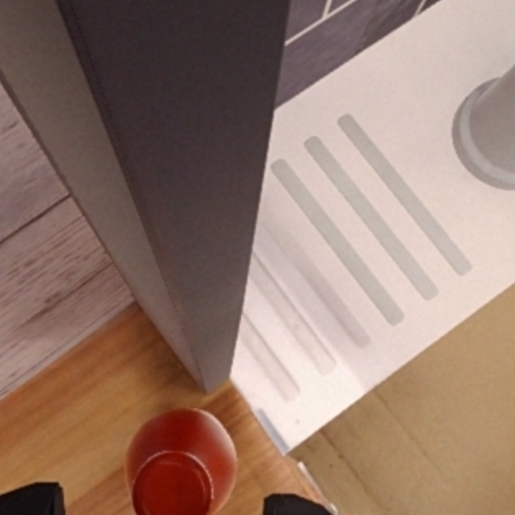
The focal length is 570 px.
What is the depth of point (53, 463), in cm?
22.0
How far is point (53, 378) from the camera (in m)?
0.225
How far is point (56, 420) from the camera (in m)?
0.223
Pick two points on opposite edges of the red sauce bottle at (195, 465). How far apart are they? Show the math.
Actual span: about 3.0 cm
Endpoints: (128, 488), (235, 452)
Apparent span = sqrt((235 - 128)^2 + (488 - 452)^2) = 113 px
